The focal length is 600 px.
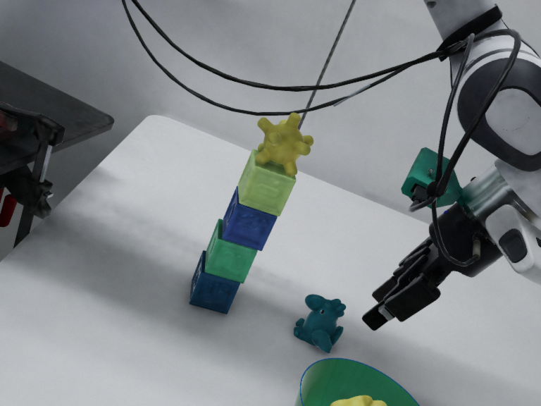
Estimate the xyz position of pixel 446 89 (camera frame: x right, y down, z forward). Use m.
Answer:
(0.370, -0.238, 1.259)

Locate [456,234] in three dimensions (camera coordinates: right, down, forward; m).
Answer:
(0.195, 0.033, 0.628)

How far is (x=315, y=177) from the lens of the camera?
53.60 inches

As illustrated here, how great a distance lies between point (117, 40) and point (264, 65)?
32.0 centimetres

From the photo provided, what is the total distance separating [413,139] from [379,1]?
0.302 meters

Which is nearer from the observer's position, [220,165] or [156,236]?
[156,236]

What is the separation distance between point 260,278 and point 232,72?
0.550 m

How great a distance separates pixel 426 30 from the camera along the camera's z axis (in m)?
1.215

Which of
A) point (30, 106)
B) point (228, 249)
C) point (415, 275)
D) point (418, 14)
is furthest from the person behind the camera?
point (418, 14)

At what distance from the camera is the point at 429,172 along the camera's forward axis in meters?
0.595

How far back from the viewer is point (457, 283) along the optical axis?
3.813ft

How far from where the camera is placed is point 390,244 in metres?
1.200

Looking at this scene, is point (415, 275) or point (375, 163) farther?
point (375, 163)

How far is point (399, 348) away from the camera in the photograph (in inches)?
34.90

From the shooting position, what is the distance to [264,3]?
1.222 meters

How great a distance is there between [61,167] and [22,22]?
1.091 ft

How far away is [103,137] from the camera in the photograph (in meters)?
1.373
